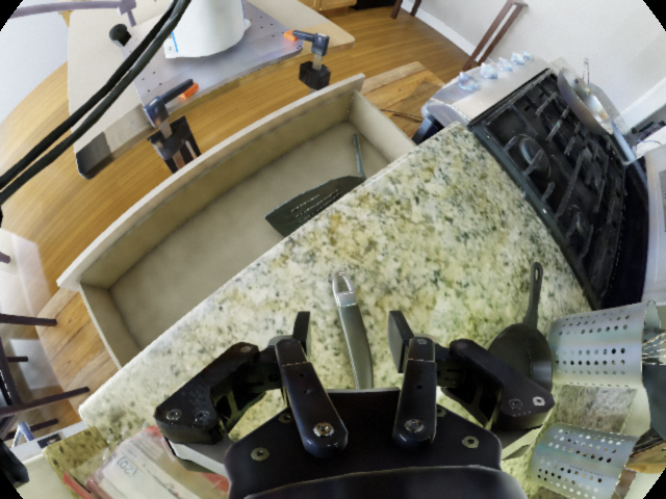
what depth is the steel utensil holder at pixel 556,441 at Roughly 25.4 centimetres
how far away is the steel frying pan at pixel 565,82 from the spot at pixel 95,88 Roughly 120.5 centimetres
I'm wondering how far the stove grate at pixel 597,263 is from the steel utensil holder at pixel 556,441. Roughly 36.3 centimetres
